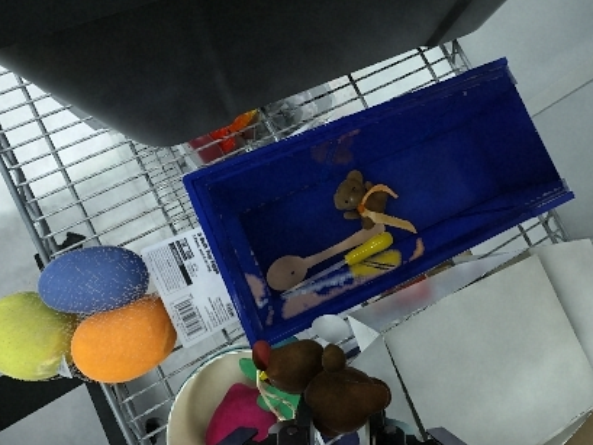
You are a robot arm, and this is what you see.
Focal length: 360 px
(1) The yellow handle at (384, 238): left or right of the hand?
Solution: right
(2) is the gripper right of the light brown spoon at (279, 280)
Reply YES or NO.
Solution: YES
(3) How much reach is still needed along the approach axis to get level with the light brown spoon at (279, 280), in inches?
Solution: 6.9
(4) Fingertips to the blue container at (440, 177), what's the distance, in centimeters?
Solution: 29.7
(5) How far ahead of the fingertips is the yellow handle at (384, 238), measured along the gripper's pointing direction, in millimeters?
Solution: 177
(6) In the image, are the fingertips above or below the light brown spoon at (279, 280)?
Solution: below
